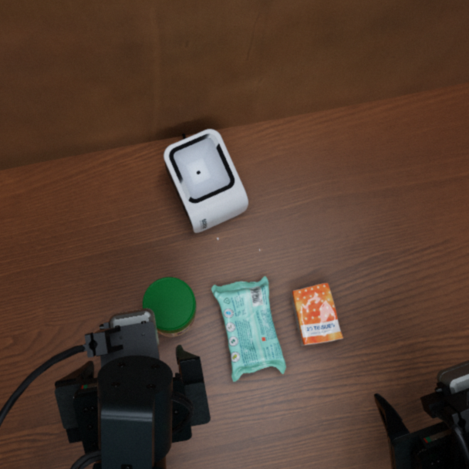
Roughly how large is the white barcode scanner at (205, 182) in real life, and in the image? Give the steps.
Actual span ≈ 13.0 cm
Edges: (186, 138), (223, 221)
Apparent span = √((223 - 186)² + (221 - 138)²) = 91 px
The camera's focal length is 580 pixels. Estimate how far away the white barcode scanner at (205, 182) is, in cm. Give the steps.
Distance from the camera = focal length · actual span / apparent span = 580 · 13.0 / 91 = 82.9 cm
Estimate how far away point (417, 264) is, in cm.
80.4
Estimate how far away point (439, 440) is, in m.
0.542
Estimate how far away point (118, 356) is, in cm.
51.5
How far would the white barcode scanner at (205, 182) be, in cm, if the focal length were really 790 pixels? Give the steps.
Distance from the camera = focal length · actual span / apparent span = 790 · 13.0 / 91 = 112.9 cm
